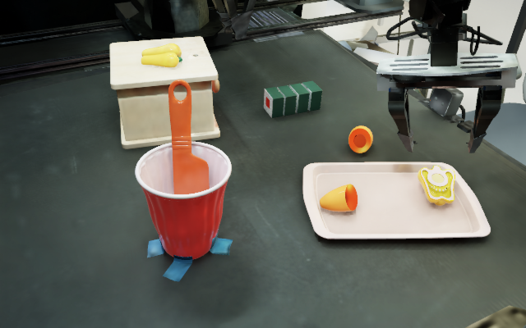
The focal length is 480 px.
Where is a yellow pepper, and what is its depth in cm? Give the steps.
Pixel: (431, 184)
Edges: (422, 185), (453, 185)
Apparent size = 453 - 422 = 31 px
Real size ≈ 4.0 cm
Distance from the camera = focal length * real size / apparent size = 480 * 4.0 / 31 = 61.9 cm
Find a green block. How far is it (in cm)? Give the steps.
Pixel: (292, 96)
Edges: (285, 85), (291, 114)
Apparent size = sqrt((291 - 285)^2 + (114 - 85)^2) = 30 px
Real size ≈ 5.1 cm
Distance from the camera = focal length * real size / apparent size = 480 * 5.1 / 30 = 81.6 cm
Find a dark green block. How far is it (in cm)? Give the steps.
Pixel: (277, 106)
Edges: (274, 86), (274, 117)
Apparent size = 117 - 86 = 31 px
Real size ≈ 5.3 cm
Distance from the camera = focal length * real size / apparent size = 480 * 5.3 / 31 = 82.1 cm
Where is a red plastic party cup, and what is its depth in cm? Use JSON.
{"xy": [173, 220], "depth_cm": 49.2}
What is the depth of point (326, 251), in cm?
55.9
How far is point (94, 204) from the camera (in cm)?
61.5
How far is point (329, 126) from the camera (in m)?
0.783
